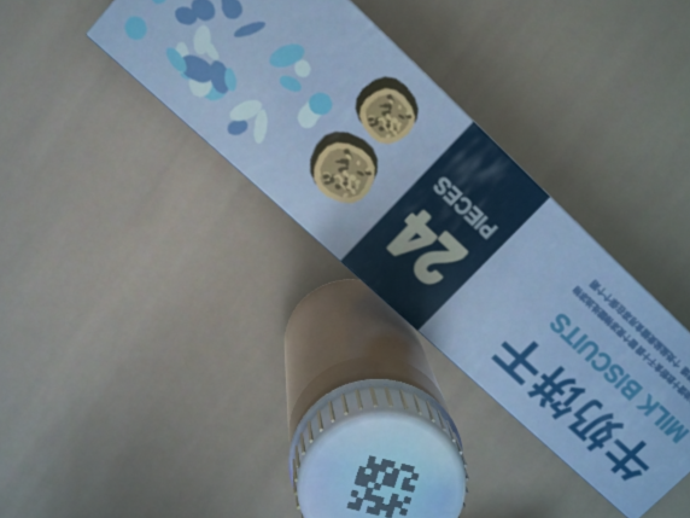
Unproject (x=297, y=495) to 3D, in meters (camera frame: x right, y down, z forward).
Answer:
(-0.012, 0.059, 0.253)

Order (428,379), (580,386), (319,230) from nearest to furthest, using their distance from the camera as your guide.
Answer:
(428,379), (319,230), (580,386)

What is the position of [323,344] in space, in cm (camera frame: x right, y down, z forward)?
(-0.6, 2.4, 29.0)

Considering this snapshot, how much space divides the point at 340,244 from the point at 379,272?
0.047 feet

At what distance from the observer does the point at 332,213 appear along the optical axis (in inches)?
11.57

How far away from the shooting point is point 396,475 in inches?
9.65

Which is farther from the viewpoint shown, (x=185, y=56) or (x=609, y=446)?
(x=609, y=446)

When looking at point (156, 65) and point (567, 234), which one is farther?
point (567, 234)

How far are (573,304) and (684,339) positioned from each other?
37mm

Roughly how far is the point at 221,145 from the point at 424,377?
8.6 cm

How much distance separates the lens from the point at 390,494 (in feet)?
0.810

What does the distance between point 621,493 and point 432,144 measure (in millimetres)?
129

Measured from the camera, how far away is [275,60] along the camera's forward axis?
11.04 inches

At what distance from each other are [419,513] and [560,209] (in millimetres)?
102

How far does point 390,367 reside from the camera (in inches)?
10.53

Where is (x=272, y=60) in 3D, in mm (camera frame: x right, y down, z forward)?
(-20, -55, 280)

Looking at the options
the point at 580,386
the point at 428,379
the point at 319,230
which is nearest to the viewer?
the point at 428,379

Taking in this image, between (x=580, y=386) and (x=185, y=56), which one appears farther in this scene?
(x=580, y=386)

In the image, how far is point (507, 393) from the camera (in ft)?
1.030

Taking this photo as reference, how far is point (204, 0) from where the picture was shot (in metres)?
0.274

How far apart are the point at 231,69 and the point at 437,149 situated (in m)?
0.062

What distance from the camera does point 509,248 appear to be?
30.1 cm

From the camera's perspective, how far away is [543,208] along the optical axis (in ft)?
0.979
